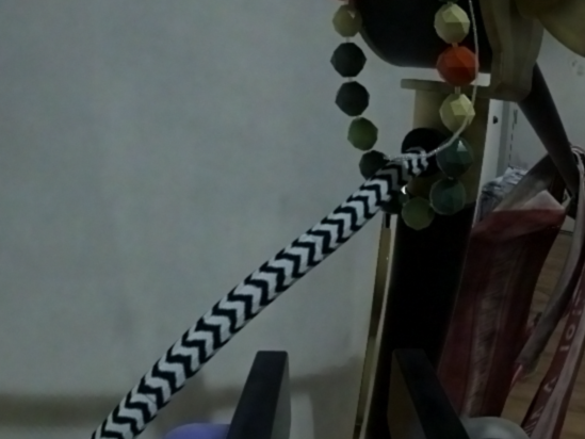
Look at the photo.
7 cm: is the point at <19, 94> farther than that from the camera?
yes
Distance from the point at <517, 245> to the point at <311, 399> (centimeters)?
39.4 cm
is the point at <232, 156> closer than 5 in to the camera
no
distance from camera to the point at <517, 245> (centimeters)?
25.3 cm
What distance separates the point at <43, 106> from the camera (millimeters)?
169 mm
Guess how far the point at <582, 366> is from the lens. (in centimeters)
132.7 cm
